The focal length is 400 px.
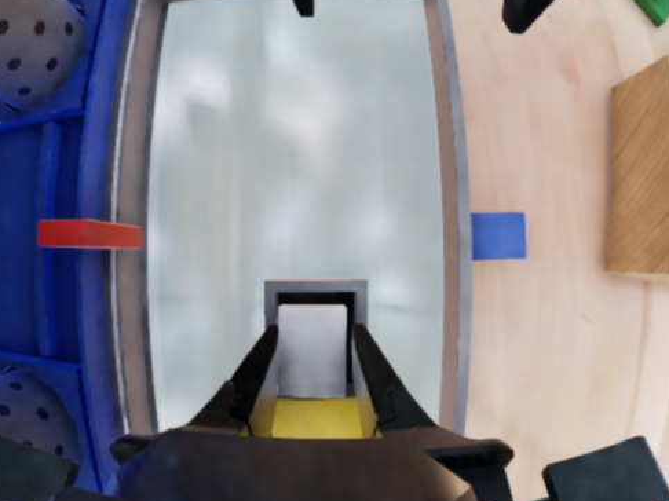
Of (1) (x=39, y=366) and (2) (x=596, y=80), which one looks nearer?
(1) (x=39, y=366)

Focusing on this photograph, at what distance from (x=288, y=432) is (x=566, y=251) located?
0.188 meters

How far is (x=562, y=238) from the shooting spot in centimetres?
21.6

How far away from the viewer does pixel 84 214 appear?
5.43 inches

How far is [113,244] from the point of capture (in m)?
0.127

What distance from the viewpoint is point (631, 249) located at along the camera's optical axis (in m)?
0.190

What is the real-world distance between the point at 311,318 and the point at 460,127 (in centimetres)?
10.2

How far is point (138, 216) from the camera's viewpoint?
17.6 centimetres

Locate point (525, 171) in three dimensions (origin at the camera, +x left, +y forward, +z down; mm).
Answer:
(-114, 216, -46)

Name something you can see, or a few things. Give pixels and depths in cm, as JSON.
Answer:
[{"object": "wooden block", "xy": [655, 230], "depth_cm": 17.0}]

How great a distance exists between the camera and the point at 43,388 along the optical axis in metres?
0.138

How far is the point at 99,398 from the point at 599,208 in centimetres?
29.6

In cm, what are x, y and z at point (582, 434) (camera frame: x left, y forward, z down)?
(-17.0, 21.6, 12.7)

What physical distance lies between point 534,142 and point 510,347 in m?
0.124

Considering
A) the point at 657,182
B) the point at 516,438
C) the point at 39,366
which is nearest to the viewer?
the point at 39,366

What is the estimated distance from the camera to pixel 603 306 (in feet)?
0.712

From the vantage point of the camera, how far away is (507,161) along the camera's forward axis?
21.5 cm

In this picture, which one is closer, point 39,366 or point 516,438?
point 39,366
